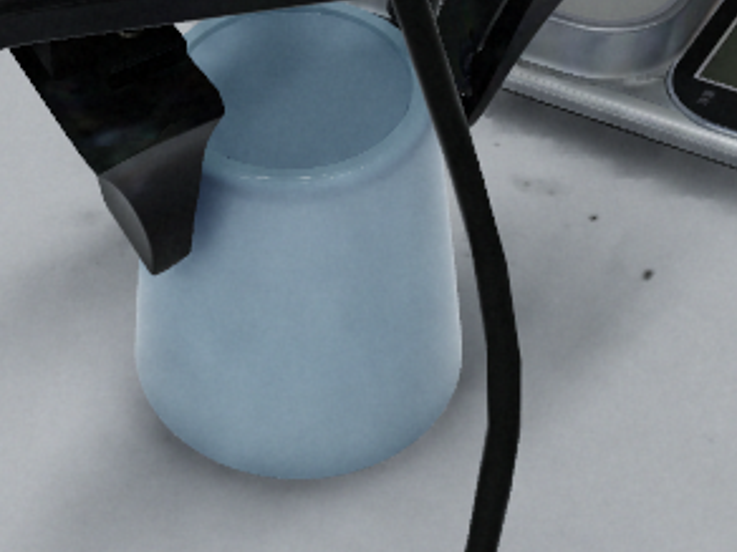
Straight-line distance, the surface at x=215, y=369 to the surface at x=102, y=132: 9.6 cm.
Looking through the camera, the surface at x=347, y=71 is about 32.9 cm away.
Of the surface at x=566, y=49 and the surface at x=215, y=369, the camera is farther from the surface at x=566, y=49.
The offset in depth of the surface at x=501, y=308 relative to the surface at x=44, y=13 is -5.9 cm.
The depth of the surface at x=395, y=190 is 31.8 cm.
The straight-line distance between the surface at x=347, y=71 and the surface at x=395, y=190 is 2.8 cm.
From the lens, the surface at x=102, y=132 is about 25.8 cm away.
